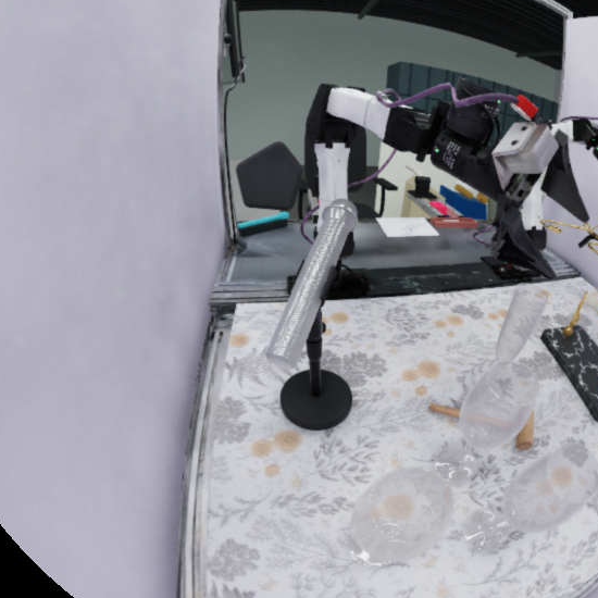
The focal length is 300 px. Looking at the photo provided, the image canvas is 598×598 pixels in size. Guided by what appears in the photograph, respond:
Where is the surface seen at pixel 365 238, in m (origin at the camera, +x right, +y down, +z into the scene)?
(0.225, -0.202, 0.985)

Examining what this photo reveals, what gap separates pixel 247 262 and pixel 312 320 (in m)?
0.587

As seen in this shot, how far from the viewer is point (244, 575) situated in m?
0.255

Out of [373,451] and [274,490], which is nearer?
[274,490]

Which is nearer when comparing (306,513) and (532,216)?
(306,513)

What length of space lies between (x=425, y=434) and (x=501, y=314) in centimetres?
39.7

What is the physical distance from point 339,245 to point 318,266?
47mm

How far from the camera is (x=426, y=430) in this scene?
411 millimetres

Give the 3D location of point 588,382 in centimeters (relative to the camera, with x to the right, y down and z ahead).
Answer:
(54.5, 19.5, 38.0)

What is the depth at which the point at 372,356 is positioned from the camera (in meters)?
0.551

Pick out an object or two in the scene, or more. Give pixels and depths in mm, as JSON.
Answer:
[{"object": "wine glass rack", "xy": [573, 352], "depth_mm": 448}, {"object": "black round stand", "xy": [315, 406], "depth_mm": 446}]

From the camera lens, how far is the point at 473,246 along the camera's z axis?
0.926 m

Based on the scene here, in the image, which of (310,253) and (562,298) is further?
(562,298)

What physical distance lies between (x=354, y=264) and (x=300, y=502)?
644 millimetres

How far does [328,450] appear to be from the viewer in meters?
0.402

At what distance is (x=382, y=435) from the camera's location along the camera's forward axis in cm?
41.5

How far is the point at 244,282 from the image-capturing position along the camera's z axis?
780 millimetres

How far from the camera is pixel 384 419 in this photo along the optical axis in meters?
0.438
